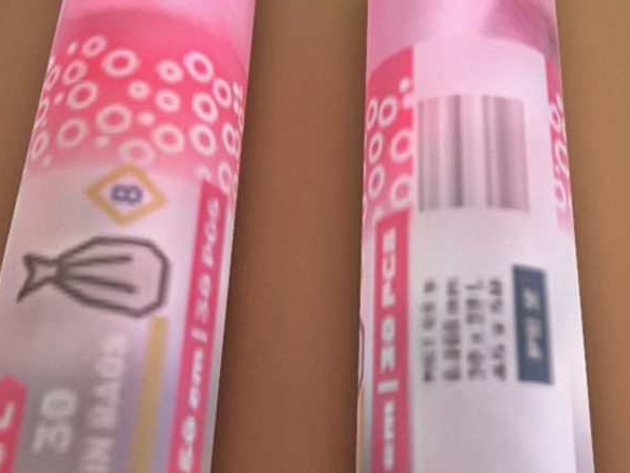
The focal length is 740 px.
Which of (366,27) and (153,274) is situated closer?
(153,274)

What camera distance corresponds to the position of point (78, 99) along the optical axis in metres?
0.107

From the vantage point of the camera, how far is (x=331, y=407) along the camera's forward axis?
0.108 m

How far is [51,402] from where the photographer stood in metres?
0.087

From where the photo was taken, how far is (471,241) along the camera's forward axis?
88mm

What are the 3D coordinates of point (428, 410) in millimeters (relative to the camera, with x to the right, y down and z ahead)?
(13, 20, 82)

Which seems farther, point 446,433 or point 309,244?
point 309,244

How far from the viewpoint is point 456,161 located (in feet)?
0.305

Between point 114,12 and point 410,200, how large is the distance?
5.2 centimetres

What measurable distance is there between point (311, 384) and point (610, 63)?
7.6 centimetres

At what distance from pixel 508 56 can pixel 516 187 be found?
0.020m

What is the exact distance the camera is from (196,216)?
4.05 inches

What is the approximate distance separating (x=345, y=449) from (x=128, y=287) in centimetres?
3.8

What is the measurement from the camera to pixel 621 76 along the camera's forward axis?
125mm

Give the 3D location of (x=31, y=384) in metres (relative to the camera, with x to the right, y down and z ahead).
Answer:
(-0.032, 0.017, 0.089)

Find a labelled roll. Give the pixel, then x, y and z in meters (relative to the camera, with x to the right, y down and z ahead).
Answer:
(493, 291), at (0.021, 0.006, 0.086)

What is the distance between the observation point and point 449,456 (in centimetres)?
7.9
